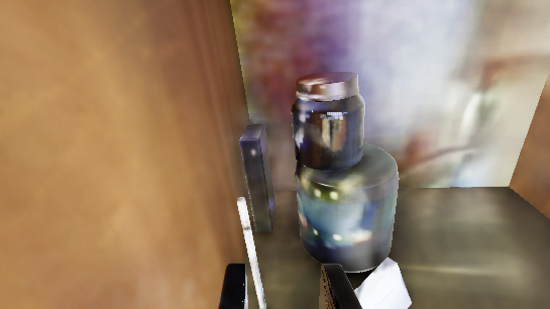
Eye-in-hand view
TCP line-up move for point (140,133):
6.5 cm to the left, 4.8 cm up
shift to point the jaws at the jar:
4.4 cm to the right, 3.0 cm up
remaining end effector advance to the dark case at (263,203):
19.1 cm
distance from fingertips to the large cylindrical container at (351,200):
13.3 cm
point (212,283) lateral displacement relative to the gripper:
4.4 cm to the left
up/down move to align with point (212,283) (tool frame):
7.7 cm down
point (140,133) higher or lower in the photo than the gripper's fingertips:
higher
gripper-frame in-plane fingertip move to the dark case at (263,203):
0.2 cm to the left, 5.9 cm down
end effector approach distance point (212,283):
8.8 cm
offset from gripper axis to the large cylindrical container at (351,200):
6.8 cm to the right, 2.0 cm down
